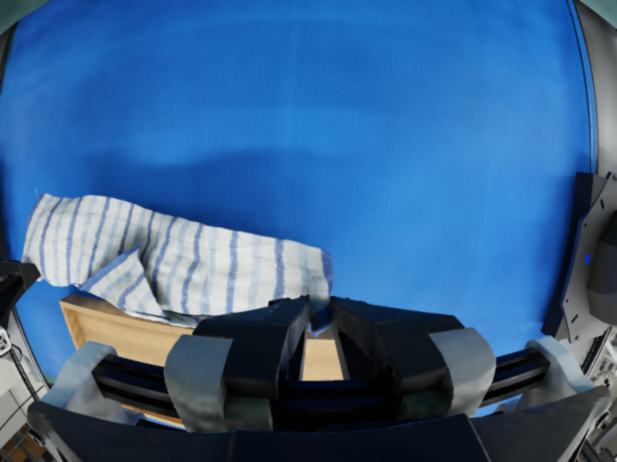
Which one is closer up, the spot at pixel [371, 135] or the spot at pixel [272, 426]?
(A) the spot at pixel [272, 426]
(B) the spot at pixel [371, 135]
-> (A)
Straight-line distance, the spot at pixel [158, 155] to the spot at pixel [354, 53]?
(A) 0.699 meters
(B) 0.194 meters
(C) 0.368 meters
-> (B)
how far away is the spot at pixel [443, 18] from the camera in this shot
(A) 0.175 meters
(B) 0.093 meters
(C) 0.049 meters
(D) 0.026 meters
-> (A)
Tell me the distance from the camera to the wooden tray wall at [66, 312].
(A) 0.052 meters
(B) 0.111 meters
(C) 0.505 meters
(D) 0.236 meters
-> (D)
